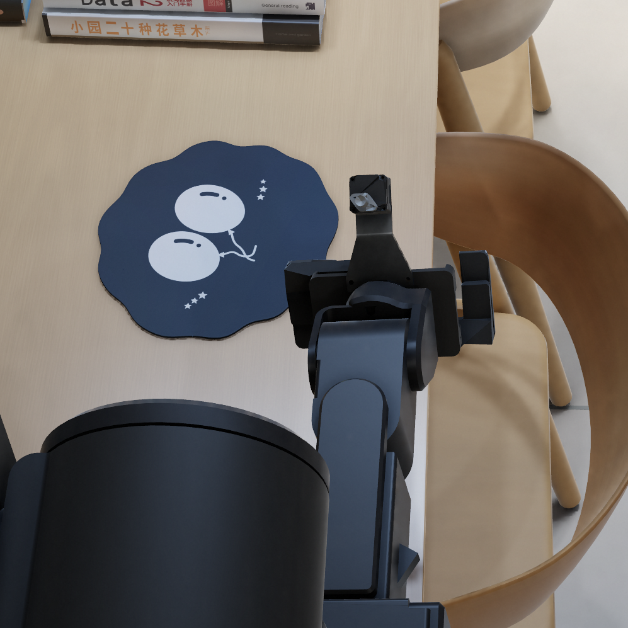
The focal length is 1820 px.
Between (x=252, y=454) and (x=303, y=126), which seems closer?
(x=252, y=454)

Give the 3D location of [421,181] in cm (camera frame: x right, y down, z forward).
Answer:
(9.5, -11.8, 161.3)

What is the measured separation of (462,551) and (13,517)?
3.507ft

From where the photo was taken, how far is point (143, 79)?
169.9 cm

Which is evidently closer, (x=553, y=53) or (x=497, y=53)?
(x=497, y=53)

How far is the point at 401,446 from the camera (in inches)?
45.76

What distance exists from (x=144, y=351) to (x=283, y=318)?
0.120m

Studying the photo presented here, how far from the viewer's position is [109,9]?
1.710 m

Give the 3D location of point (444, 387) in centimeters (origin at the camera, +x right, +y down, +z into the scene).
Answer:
(13.2, 7.4, 184.7)

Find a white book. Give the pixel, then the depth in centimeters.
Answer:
(185, 29), 170.9 centimeters

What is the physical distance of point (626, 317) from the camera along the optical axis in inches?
62.82

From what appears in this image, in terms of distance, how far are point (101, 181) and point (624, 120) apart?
120.1 centimetres

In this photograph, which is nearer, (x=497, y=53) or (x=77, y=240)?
(x=77, y=240)

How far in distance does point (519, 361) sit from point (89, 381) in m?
0.532

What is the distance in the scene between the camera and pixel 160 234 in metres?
1.588

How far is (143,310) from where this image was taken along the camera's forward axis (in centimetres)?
154.1

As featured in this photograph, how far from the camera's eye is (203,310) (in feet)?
5.047

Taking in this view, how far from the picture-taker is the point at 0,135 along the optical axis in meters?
1.666
